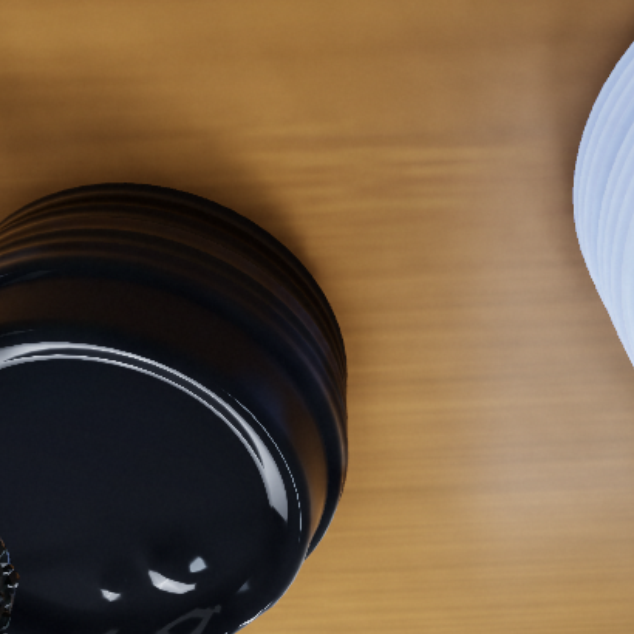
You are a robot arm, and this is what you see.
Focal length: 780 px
<question>Judging from the image, how far is the black lid near (126, 441) from pixel (322, 362)?
[1] 2 centimetres [2] 4 centimetres</question>
<answer>2</answer>
<question>Judging from the image, how far is pixel (33, 538) from pixel (102, 327)?
[1] 5 centimetres [2] 10 centimetres</question>
<answer>1</answer>
<question>Judging from the image, how far is pixel (85, 297) from pixel (147, 311)? Roughly is fine.</question>
<answer>1 centimetre</answer>
